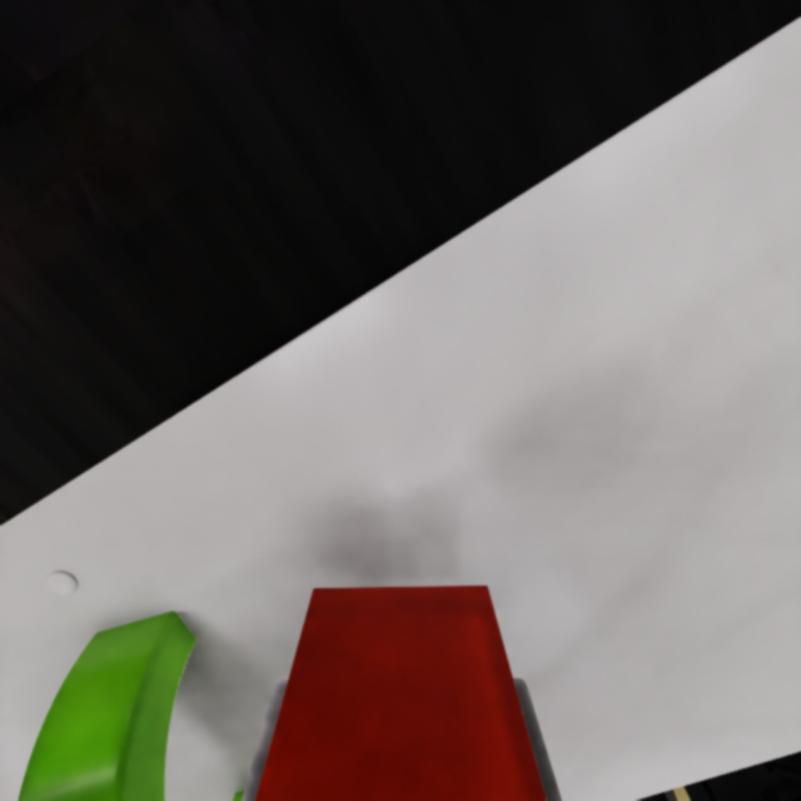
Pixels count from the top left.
What's the along-axis gap between the gripper tips and the green arch block located at (107, 746)? Give it in inches. -> 0.4 in.
Side offset from my fingertips to the green arch block located at (107, 746)? Give it in inches. -> Left 3.9 in.
In the wrist camera image, does the gripper need to move up or down to point straight at the green arch block located at (107, 746)? -> Down.
